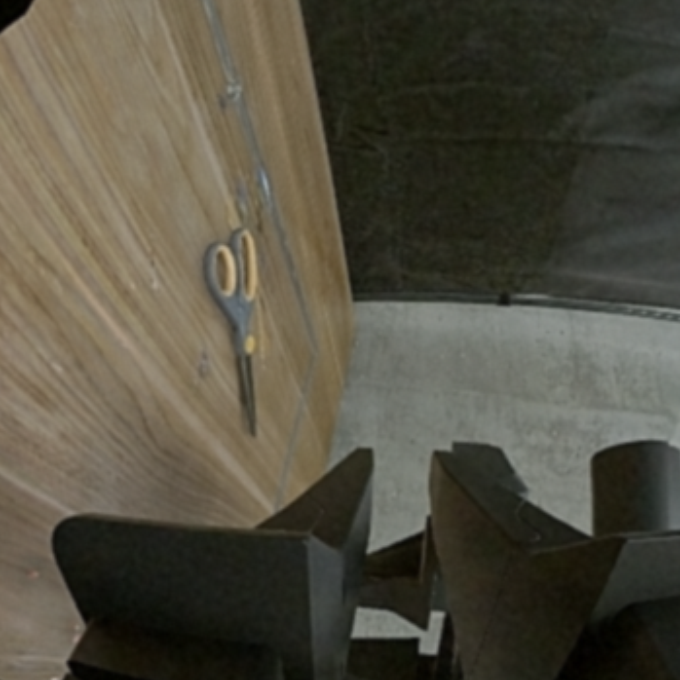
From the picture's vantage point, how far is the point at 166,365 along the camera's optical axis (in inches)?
11.76

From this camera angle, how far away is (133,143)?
9.54 inches

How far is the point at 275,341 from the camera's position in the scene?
515mm

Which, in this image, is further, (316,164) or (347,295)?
(347,295)

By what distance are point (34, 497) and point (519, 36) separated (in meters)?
0.711

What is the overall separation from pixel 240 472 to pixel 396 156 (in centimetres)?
55.8

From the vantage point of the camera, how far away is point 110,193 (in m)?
0.229

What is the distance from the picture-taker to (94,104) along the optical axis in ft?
0.663

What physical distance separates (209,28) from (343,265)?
575 millimetres

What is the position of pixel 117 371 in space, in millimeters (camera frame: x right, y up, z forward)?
(-136, -14, 246)

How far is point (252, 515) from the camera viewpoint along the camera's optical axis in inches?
17.92

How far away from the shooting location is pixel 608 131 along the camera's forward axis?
0.566 m

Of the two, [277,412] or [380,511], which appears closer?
[277,412]

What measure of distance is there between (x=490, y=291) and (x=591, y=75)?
1.713 feet

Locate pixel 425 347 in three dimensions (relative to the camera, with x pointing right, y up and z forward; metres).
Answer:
(0.188, -0.015, 0.955)

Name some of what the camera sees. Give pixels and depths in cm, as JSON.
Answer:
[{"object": "scissors", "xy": [236, 308], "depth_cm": 38.2}]

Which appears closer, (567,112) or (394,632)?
(567,112)

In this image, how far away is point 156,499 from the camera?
281mm
